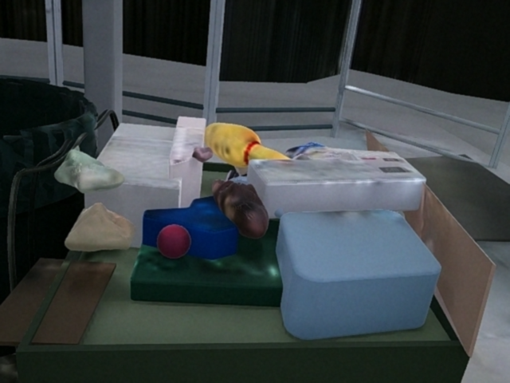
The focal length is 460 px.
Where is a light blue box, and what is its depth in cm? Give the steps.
Position in the image: (342, 253)
Edge pixels: (281, 277), (439, 263)
Size in pixels = √((439 - 281)² + (277 - 263)²) = 159 px
True size ≈ 10.9 cm
Distance = focal length × true size / size in pixels = 460 × 10.9 / 159 = 31.5 cm
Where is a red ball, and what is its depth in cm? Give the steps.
Position in the image: (180, 240)
Edge pixels: (161, 229), (185, 253)
Size in pixels = √((185 - 161)² + (253 - 229)²) = 34 px
True size ≈ 2.3 cm
Distance = focal length × true size / size in pixels = 460 × 2.3 / 34 = 31.1 cm
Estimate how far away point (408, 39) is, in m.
1.429
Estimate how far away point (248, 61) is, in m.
1.350
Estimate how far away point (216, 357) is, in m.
0.274
